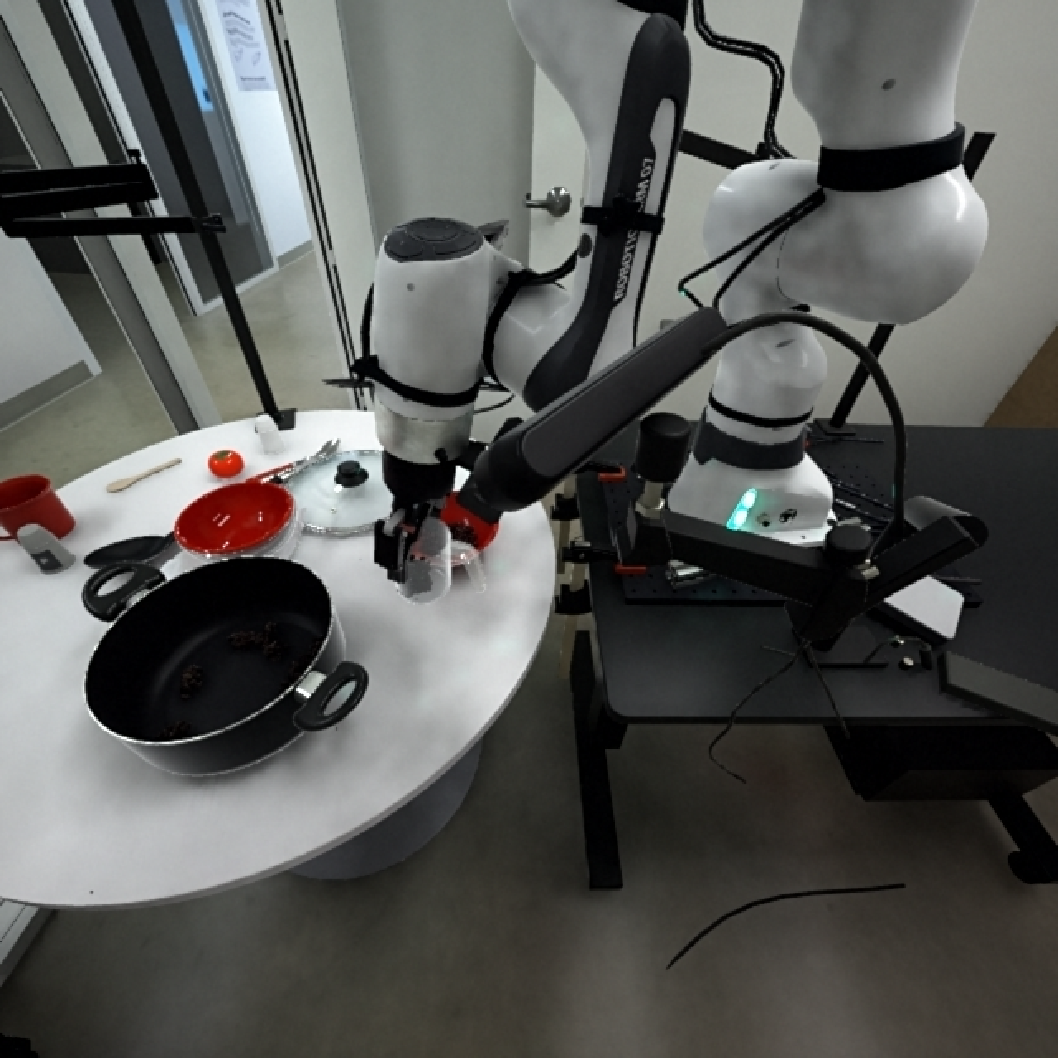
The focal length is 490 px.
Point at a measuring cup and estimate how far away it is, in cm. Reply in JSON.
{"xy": [422, 584], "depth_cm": 57.2}
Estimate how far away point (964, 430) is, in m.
0.965
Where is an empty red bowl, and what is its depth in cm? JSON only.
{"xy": [257, 516], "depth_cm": 80.8}
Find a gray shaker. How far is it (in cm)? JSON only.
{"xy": [42, 551], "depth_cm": 71.1}
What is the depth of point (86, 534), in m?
0.798
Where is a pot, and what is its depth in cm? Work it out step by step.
Location: (238, 710)
Endpoints: (219, 560), (230, 771)
Apparent size = sqrt((230 - 219)^2 + (771 - 560)^2) = 211 px
Real size: about 25.7 cm
Depth = focal length * real size / apparent size = 490 * 25.7 / 211 = 59.7 cm
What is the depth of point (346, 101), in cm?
152.2
